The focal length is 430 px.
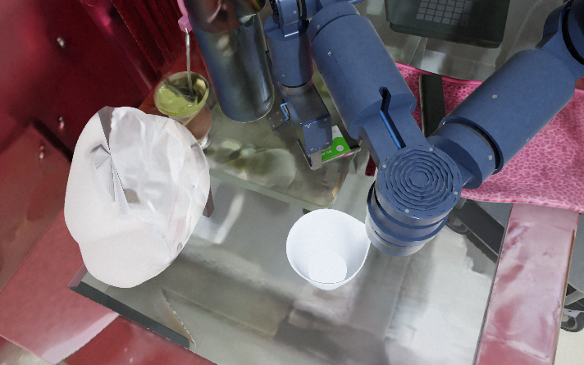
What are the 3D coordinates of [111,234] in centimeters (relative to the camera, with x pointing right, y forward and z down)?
(-20.8, 48.8, 6.0)

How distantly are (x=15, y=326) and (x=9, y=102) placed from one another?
52.1cm

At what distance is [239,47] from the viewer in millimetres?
683

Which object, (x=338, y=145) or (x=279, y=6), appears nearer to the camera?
(x=279, y=6)

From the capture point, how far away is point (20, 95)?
0.967 m

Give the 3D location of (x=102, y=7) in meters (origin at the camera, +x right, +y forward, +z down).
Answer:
(-0.348, 0.780, -0.322)

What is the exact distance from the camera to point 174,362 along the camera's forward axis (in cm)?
64.1

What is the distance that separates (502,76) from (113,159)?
442 millimetres

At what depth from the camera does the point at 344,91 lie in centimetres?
41.1

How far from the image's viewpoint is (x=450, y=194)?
37.1 centimetres

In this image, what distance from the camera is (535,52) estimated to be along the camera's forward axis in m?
0.466

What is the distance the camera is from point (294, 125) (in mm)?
661

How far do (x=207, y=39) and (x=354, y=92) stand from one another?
35.5 centimetres

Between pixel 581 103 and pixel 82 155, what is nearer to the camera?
pixel 82 155

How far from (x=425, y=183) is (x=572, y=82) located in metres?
0.225

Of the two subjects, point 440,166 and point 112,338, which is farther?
point 112,338

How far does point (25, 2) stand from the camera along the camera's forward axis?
35.72 inches
